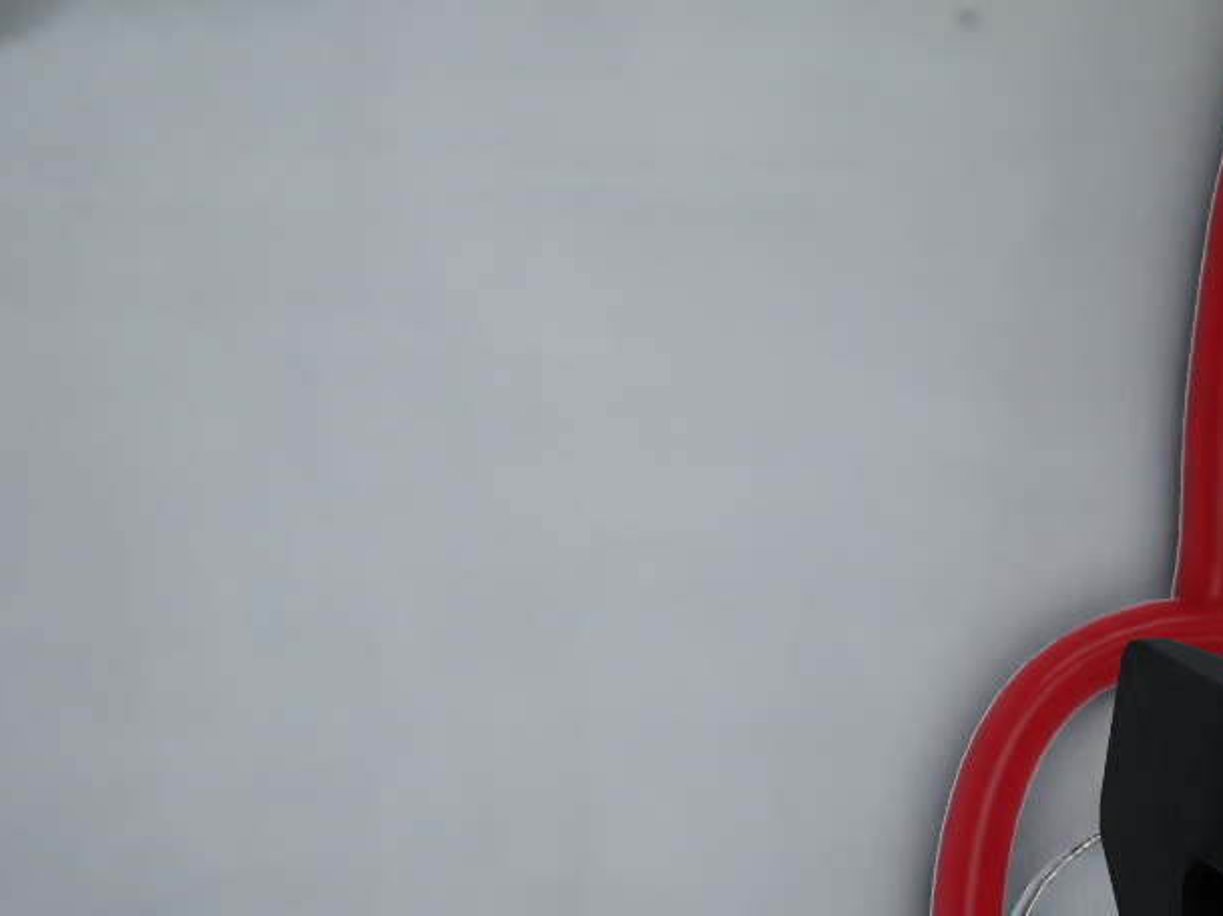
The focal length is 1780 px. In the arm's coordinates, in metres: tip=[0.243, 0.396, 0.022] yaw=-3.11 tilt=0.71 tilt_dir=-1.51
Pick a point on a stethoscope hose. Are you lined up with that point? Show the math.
Stethoscope hose: pixel (1207, 585)
Going straight down, the gripper lands at: (499, 833)
Gap right in the picture ≈ 0.085 m
Gap up in the picture ≈ 0.028 m
Picture right, in the arm's axes = (cos(yaw), sin(yaw)) = (cos(-3.11), sin(-3.11)) = (-1.000, -0.032)
Picture up, in the arm's axes = (-sin(yaw), cos(yaw)) = (0.032, -1.000)
Move = gap right × picture right + gap up × picture up = 0.085 × (-1.000, -0.032) + 0.028 × (0.032, -1.000) = (-0.084, -0.031) m
Target = tip + move = (0.243, 0.396) + (-0.084, -0.031) = (0.159, 0.365) m
Length of the move = √((-0.084)² + (-0.031)²) = 0.090 m
Lined up (within 0.02 m)? 0.090 ≥ 0.02, so no
